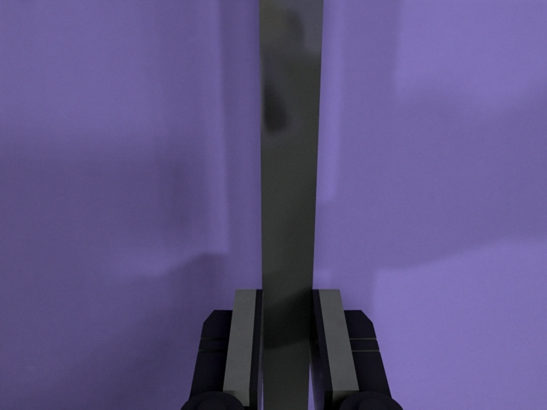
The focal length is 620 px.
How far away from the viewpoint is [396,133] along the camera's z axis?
0.16m

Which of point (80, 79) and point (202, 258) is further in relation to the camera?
point (202, 258)

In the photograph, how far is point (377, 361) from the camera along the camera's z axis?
133mm

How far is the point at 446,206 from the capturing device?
6.76 inches

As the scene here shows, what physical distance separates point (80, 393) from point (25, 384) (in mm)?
18

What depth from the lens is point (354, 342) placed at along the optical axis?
0.14 m

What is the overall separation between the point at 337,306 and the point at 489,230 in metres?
0.06

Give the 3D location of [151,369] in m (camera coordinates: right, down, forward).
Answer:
(-0.039, 0.053, 0.200)

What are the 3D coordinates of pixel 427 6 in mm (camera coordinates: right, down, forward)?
(36, -46, 146)

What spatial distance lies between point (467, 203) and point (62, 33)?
11.4 cm

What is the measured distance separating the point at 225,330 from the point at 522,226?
0.09 meters

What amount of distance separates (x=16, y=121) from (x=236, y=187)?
2.32 inches

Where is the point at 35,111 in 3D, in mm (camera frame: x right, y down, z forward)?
(-60, -24, 158)

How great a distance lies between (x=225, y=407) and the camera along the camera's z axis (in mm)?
114

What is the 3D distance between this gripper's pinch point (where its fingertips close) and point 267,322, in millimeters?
9

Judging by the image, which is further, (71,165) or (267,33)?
(71,165)

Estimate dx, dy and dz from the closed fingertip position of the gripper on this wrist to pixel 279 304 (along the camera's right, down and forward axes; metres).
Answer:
(-0.002, -0.007, 0.004)

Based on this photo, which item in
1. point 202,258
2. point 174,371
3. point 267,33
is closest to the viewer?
point 267,33

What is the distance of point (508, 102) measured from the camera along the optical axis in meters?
0.16

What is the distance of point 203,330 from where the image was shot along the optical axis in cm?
14.2

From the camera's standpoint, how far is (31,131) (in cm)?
16.1

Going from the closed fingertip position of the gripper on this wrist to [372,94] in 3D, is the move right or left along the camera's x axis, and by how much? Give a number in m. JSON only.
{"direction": "right", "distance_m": 0.021}

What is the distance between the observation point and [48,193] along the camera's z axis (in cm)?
16.9

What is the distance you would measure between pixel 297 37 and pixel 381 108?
4.2 centimetres

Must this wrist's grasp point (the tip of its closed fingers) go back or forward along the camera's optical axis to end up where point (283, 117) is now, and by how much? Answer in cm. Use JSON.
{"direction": "back", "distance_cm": 2.0}

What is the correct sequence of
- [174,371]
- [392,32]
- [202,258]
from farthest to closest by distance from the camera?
[174,371] > [202,258] > [392,32]

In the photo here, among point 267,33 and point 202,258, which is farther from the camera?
point 202,258
